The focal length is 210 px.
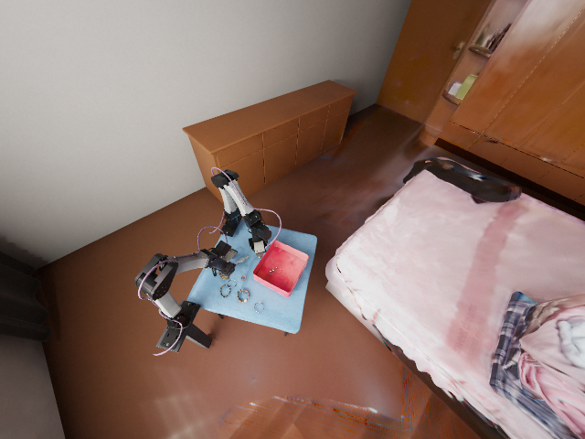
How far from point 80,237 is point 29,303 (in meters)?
0.561

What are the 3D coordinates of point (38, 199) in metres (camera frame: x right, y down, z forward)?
(-1.696, -0.131, 1.401)

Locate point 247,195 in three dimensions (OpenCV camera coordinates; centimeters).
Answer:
(-48.3, -25.9, 223.8)

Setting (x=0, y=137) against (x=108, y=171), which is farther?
(x=108, y=171)

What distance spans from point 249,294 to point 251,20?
6.711ft

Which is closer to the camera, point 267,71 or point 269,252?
point 269,252

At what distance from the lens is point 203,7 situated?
4.607ft

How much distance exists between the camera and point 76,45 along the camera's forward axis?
113.1 centimetres

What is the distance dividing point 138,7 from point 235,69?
70.8 cm

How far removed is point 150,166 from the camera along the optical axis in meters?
1.777

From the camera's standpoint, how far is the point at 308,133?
233.1 centimetres

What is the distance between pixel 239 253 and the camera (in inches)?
50.12

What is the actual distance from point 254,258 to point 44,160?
145.2 centimetres

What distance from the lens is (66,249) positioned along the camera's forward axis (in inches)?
66.94

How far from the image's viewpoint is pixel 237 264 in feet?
4.026

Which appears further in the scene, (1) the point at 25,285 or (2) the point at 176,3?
(1) the point at 25,285

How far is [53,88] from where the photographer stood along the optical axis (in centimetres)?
116.3

